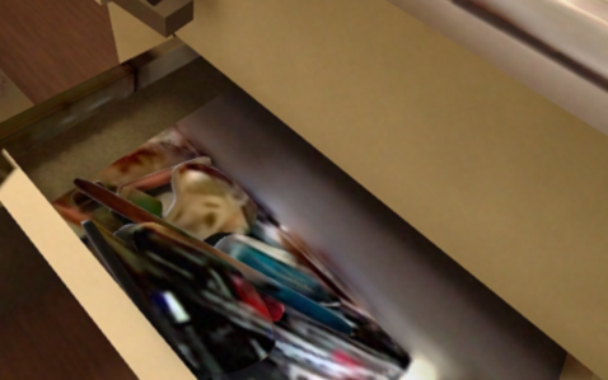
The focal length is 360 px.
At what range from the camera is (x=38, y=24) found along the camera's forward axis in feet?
3.167

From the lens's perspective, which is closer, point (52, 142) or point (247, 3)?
point (247, 3)

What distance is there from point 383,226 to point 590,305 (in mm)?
112

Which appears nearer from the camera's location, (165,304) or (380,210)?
(165,304)

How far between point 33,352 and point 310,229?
66.7cm

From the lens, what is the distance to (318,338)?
22.2cm

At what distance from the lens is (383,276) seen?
0.252 m

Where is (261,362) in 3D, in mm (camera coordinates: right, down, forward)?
(-25, 94, 207)

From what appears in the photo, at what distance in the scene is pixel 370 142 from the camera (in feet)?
0.684

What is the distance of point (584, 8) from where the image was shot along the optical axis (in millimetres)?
116

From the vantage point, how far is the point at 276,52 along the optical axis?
0.208 meters

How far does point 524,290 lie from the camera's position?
0.688ft

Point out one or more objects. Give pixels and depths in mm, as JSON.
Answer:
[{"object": "teal packet", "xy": [290, 272], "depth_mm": 215}]

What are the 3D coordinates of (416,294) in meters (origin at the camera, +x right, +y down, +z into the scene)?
(0.069, 0.065, 0.253)

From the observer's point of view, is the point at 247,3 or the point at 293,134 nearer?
the point at 247,3

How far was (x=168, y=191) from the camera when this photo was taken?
23.8 cm

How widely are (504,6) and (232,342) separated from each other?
0.572 feet

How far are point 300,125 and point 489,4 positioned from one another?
133 millimetres
